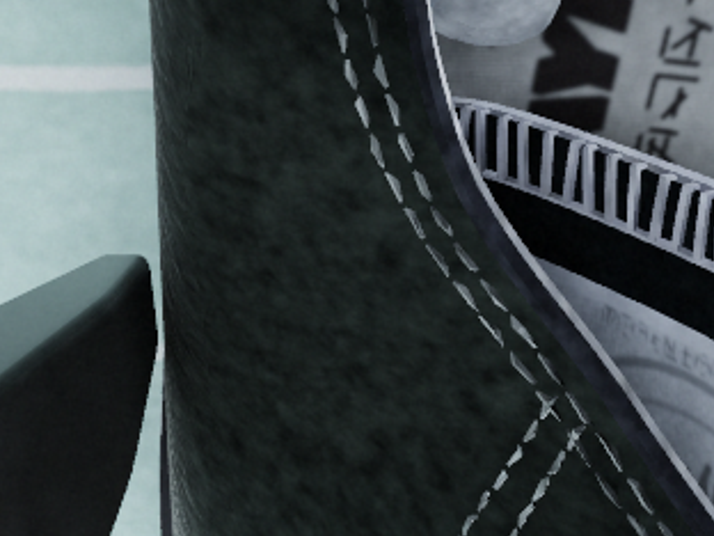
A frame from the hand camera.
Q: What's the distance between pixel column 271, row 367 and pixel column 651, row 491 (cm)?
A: 3 cm
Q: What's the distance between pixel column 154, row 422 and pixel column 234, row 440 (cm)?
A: 6 cm
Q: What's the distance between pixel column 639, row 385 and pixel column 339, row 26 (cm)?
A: 4 cm
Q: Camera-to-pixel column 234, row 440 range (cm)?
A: 10 cm
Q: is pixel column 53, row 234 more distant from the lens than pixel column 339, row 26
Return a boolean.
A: True
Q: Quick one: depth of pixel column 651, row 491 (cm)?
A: 7 cm
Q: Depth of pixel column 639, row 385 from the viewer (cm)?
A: 9 cm
